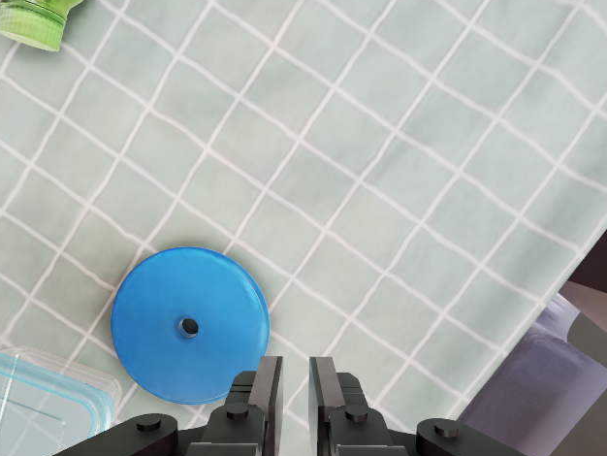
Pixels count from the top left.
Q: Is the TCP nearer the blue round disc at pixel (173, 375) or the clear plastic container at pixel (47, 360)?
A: The blue round disc.
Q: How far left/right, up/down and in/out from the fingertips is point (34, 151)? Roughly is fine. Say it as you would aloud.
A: Left eighteen centimetres / up eight centimetres / forward twenty-one centimetres.
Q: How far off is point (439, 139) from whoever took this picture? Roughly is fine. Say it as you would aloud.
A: Thirty-two centimetres.
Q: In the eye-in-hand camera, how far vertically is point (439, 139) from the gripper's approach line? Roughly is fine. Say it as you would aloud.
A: Up nine centimetres.
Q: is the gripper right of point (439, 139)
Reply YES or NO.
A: NO.
